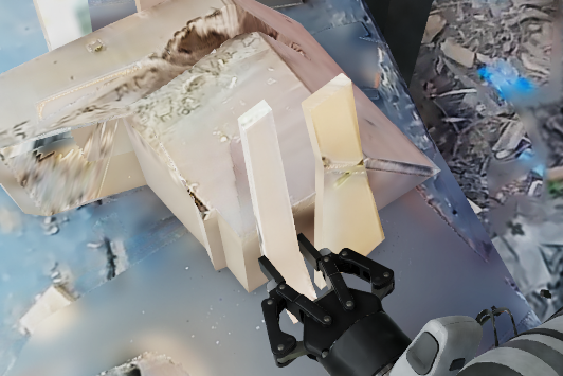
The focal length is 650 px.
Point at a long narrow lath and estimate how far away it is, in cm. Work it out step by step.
Position in the image: (270, 219)
Endpoints: (253, 208), (289, 199)
Size in pixels = √((289 - 253)² + (208 - 199)²) = 37 px
True size ≈ 3.5 cm
Distance = focal length · true size / size in pixels = 650 · 3.5 / 37 = 61.5 cm
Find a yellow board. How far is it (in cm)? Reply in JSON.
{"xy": [357, 224], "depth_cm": 74.8}
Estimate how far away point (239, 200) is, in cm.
66.6
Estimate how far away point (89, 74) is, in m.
0.732
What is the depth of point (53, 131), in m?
0.691
